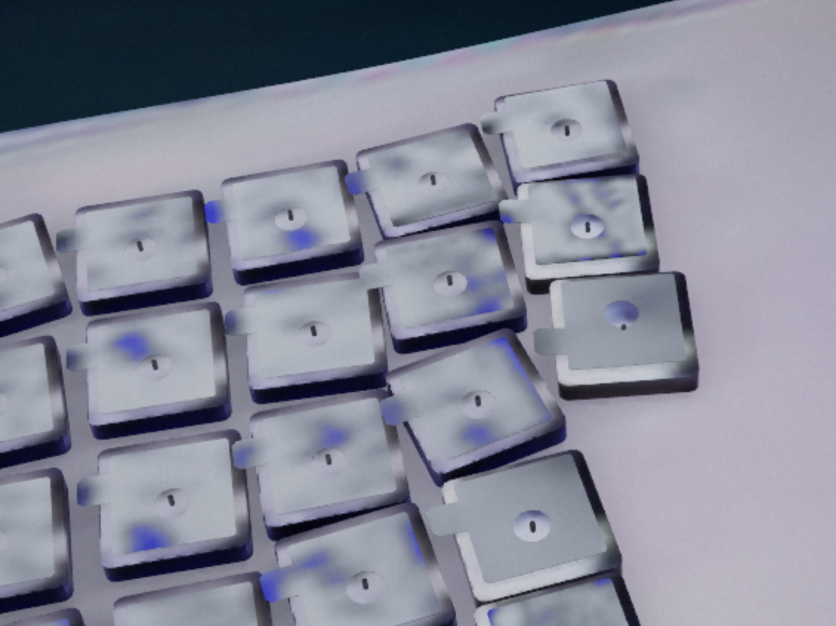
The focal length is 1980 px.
Planning a pinch grasp: is the whitish-grey square tile seen at (x=185, y=489) narrower than the 2 inches finger gap?
yes

